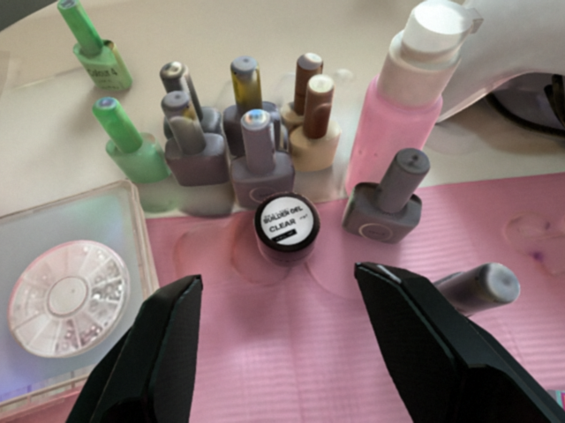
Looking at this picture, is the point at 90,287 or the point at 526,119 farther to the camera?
the point at 526,119

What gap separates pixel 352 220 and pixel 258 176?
61 millimetres

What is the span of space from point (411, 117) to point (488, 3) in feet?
0.424

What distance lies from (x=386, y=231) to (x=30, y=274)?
192 millimetres

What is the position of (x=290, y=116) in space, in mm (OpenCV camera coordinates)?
(4, -61, 200)

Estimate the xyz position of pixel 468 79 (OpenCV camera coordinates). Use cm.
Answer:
(11.4, -8.1, 19.7)

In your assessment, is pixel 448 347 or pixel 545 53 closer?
pixel 448 347

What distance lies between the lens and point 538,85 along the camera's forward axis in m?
0.254

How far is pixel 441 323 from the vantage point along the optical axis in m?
0.063

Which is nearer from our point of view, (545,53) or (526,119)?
(545,53)

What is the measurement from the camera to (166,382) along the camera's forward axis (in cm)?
5.9

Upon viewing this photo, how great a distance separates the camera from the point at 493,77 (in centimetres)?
18.7

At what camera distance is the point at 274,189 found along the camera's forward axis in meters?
0.192

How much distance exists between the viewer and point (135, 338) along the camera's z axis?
0.199ft

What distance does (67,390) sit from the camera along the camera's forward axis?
14.4 centimetres

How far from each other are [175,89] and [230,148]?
0.191 ft

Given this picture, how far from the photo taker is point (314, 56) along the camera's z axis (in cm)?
17.2
